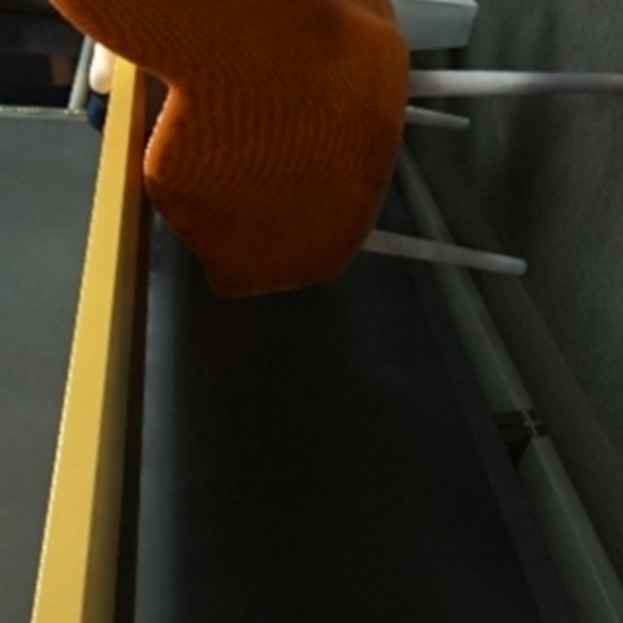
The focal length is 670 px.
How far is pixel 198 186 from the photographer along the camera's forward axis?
2.746ft

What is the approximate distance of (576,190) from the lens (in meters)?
1.091

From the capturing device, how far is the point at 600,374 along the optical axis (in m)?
1.079

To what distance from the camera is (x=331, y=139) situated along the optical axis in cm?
85.7

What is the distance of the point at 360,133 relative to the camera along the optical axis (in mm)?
869

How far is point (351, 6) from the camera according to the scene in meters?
0.839

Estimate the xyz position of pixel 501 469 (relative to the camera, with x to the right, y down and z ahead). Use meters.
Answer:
(0.331, 0.258, 1.190)

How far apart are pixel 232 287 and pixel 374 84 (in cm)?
36.9

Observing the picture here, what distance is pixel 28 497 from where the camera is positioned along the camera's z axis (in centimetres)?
107.8

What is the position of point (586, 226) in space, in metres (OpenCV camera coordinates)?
(0.464, -0.144, 1.074)

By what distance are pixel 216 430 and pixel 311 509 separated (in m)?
0.202

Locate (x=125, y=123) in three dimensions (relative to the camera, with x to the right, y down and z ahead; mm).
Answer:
(-235, -246, 862)

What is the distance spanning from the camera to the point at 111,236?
717mm

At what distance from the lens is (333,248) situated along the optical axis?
3.379 ft

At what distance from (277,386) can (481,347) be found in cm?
44.9
